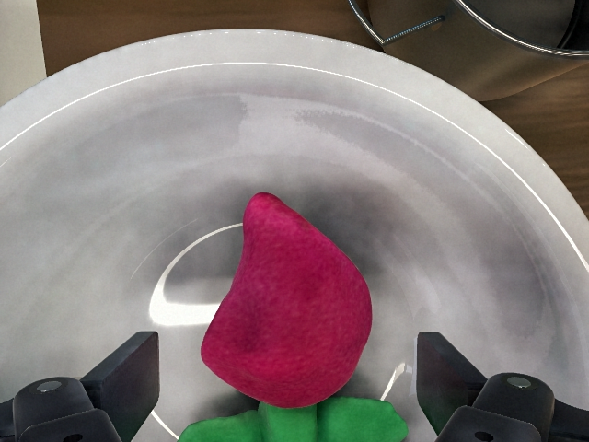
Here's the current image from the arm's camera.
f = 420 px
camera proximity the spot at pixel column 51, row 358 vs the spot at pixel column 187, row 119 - the spot at pixel column 187, row 119
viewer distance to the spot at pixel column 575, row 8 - 174 mm
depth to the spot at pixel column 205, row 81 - 106 mm
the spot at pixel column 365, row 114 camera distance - 112 mm
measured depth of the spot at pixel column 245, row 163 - 156 mm
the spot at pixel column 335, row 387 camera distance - 145 mm
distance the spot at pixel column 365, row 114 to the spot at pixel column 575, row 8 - 129 mm
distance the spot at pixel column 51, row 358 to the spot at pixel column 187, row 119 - 104 mm
